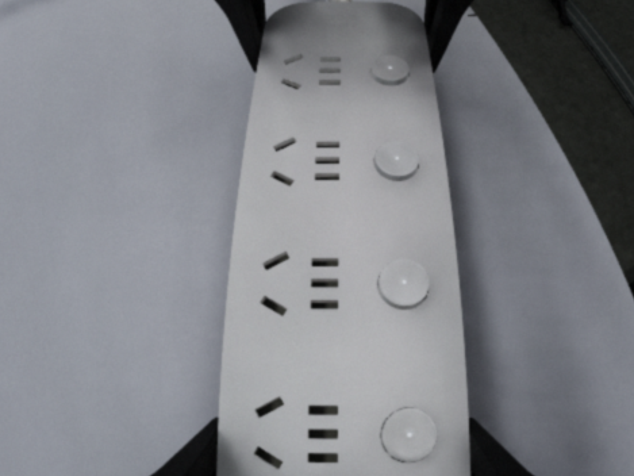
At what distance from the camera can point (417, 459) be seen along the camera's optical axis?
0.348 feet

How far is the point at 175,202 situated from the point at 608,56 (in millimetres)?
1323

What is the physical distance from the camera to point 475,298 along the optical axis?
0.526 feet

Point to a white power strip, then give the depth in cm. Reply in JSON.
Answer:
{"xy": [312, 331], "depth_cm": 12.5}

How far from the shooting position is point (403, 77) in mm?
161

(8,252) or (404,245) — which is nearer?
(404,245)

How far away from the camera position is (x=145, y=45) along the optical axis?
22.7cm

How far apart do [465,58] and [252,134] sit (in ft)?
0.400

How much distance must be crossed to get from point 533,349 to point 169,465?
0.414 ft

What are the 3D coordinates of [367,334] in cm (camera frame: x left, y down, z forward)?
(-1.3, 2.6, 12.4)

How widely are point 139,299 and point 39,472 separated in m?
0.081

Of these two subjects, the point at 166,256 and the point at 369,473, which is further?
the point at 166,256

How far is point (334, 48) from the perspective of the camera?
17.3cm

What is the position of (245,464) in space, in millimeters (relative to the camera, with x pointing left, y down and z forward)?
(19, 59, 110)

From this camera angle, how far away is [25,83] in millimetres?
226

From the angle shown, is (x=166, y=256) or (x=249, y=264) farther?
(x=166, y=256)

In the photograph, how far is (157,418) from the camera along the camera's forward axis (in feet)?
0.487

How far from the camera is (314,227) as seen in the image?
0.456 feet
